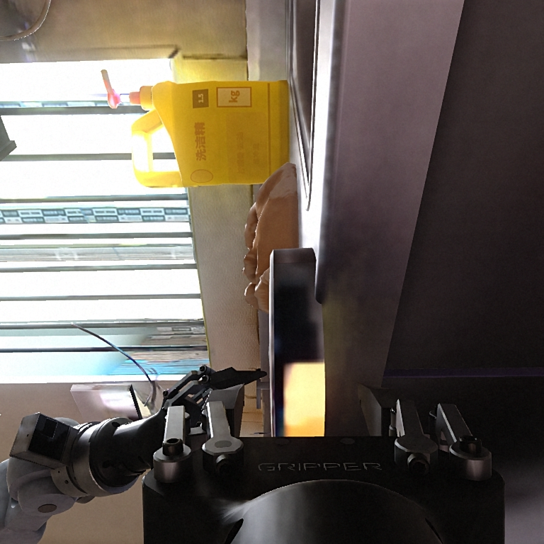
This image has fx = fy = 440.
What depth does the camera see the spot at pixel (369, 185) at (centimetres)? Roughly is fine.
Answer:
It's 20 cm away.
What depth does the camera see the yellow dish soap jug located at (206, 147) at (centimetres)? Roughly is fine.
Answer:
It's 62 cm away.
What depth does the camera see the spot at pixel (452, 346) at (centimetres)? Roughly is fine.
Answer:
It's 29 cm away.
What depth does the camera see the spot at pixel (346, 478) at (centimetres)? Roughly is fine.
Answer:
It's 11 cm away.
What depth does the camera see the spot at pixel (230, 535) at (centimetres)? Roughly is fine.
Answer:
It's 9 cm away.
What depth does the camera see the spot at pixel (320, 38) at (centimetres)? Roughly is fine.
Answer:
It's 23 cm away.
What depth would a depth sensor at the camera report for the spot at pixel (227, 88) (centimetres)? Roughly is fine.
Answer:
The camera is 60 cm from the spot at pixel (227, 88).
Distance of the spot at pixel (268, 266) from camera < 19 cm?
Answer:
no
